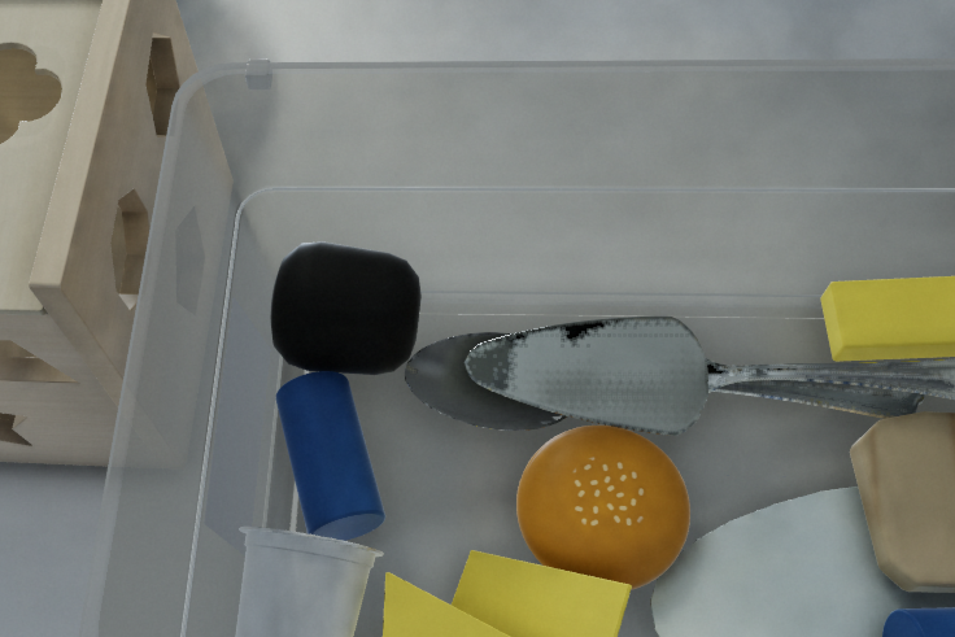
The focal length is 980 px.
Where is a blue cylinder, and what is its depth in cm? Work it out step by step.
Position in the image: (312, 432)
Endpoints: (292, 465), (367, 446)
Size in pixels = √((367 − 292)² + (465 − 446)²) = 77 px
Physical size ≈ 2.8 cm
Distance = focal length × physical size / size in pixels = 980 × 2.8 / 77 = 35.6 cm
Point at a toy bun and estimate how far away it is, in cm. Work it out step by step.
Position in the image: (637, 524)
Endpoints: (520, 479), (688, 526)
Size in pixels = √((688 − 520)² + (526 − 479)²) = 174 px
Physical size ≈ 6.1 cm
Distance = focal length × physical size / size in pixels = 980 × 6.1 / 174 = 34.4 cm
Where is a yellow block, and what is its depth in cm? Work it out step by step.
Position in the image: (901, 323)
Endpoints: (908, 277), (912, 357)
Size in pixels = √((912 − 908)² + (357 − 277)²) = 80 px
Physical size ≈ 3.1 cm
Distance = focal length × physical size / size in pixels = 980 × 3.1 / 80 = 38.0 cm
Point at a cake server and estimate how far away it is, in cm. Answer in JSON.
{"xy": [662, 358], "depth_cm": 37.5}
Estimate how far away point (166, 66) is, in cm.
35.6
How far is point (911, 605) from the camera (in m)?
0.344
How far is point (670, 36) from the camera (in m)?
0.474
